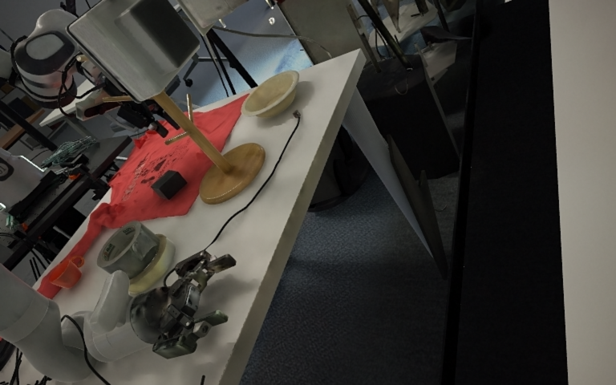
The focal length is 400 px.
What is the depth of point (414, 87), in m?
1.300
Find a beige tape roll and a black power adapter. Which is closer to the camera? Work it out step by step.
Beige tape roll: at (147, 281), depth ≈ 71.3 cm
Black power adapter: at (166, 190), depth ≈ 88.5 cm
Comparison: 71.3 < 88.5
Closer: beige tape roll
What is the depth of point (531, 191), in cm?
130.9
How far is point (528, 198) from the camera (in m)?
1.298
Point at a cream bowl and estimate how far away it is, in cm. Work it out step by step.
Position in the image: (284, 88)
Edge pixels: (246, 116), (299, 77)
Size in the image = sqrt((299 - 246)^2 + (116 - 77)^2) = 66 px
Actual size ≈ 14.6 cm
Depth = focal length * actual size / size in the image = 400 * 14.6 / 66 = 88.5 cm
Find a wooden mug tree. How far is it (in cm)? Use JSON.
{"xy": [230, 167], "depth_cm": 82.9}
